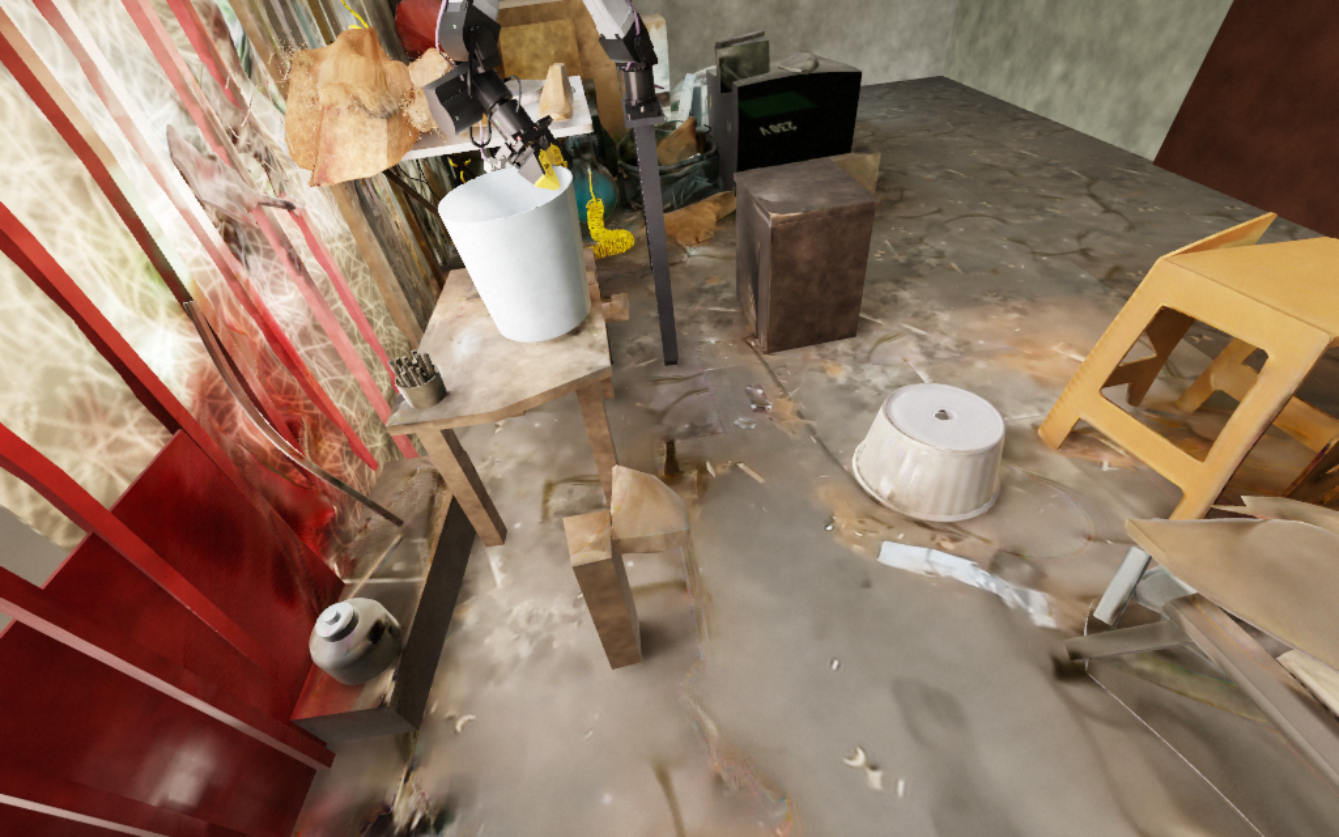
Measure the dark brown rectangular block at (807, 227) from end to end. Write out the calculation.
True span: about 52.7 cm
Opposite edges: (806, 162), (810, 345)
Span in the image = sqrt((810 - 806)^2 + (345 - 162)^2) = 183 px
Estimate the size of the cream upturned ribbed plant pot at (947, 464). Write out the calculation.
True span: about 29.3 cm
Opposite edges: (922, 520), (934, 383)
Span in the image = sqrt((934 - 922)^2 + (520 - 383)^2) = 138 px
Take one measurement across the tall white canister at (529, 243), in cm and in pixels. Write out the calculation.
True span: about 30.2 cm
Opposite edges: (494, 171), (571, 329)
Span in the image = sqrt((571 - 494)^2 + (329 - 171)^2) = 176 px
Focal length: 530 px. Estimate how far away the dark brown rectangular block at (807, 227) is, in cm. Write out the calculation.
Depth = focal length * true span / span in the image = 530 * 52.7 / 183 = 152.6 cm
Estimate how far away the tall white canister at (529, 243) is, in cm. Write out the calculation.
Depth = focal length * true span / span in the image = 530 * 30.2 / 176 = 90.9 cm
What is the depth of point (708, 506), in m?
1.14
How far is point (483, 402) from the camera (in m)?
0.85
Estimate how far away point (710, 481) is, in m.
1.20
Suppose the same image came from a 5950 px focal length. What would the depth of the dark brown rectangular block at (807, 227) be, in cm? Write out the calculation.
Depth = focal length * true span / span in the image = 5950 * 52.7 / 183 = 1713.5 cm
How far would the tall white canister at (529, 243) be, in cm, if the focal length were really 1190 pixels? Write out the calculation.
Depth = focal length * true span / span in the image = 1190 * 30.2 / 176 = 204.2 cm
